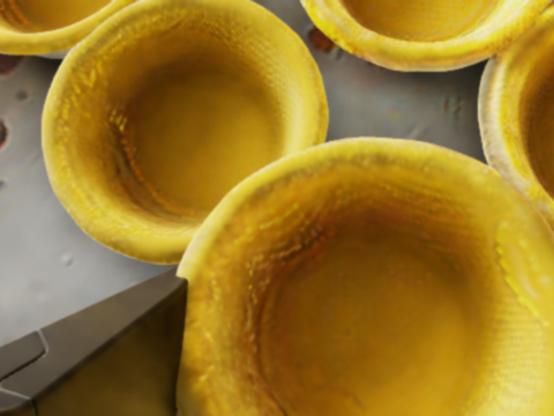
what depth is the spot at pixel 259,336 at
Report lengths in cm. Round it.
11 centimetres
what depth is the spot at pixel 275,386 at
Report lengths in cm. Round it.
11 centimetres
what depth is the spot at pixel 96,96 at
Report lengths in cm. Round it.
15 centimetres
what depth is the spot at pixel 214,136 at
Report lengths in cm. Round it.
16 centimetres
what depth is the spot at pixel 74,110 at
Report lengths in cm. Round it.
15 centimetres
